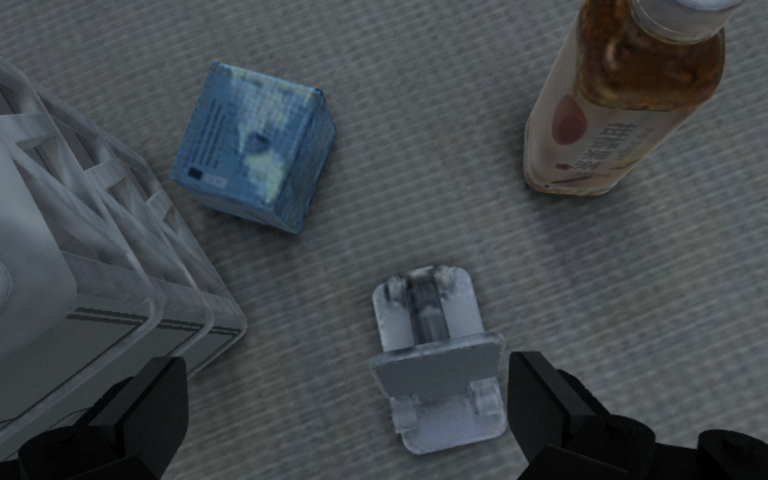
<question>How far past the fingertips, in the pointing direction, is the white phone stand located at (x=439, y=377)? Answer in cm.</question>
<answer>12 centimetres</answer>
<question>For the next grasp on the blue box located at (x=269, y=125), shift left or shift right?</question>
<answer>left</answer>
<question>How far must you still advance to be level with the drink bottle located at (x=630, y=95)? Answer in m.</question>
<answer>0.09 metres</answer>
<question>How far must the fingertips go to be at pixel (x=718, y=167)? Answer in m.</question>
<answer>0.33 metres</answer>
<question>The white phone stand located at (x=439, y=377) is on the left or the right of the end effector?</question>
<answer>right</answer>
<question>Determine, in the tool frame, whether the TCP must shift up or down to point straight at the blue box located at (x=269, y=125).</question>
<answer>up</answer>
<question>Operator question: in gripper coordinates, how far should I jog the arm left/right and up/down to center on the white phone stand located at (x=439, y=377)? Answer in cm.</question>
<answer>5 centimetres right / 6 centimetres down</answer>
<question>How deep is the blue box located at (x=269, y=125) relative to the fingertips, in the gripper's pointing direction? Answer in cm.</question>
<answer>19 centimetres</answer>
